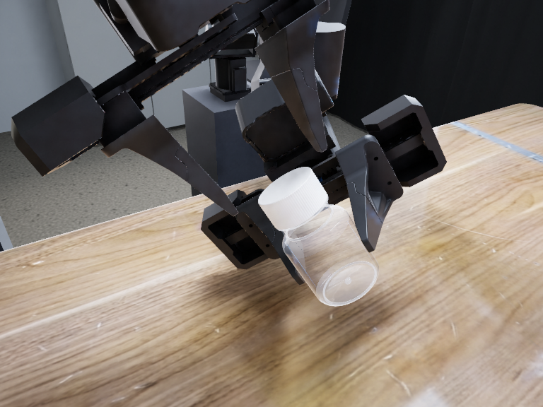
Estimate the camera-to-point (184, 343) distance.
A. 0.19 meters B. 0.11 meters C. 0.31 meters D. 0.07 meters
C
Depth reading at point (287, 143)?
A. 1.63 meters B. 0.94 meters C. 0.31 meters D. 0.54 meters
C
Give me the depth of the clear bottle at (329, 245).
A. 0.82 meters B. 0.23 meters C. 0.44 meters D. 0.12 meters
B
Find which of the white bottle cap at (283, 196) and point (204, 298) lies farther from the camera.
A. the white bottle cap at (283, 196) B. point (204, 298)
B
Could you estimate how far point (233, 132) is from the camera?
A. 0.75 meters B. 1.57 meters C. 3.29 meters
A
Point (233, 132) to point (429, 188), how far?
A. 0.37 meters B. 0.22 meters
A
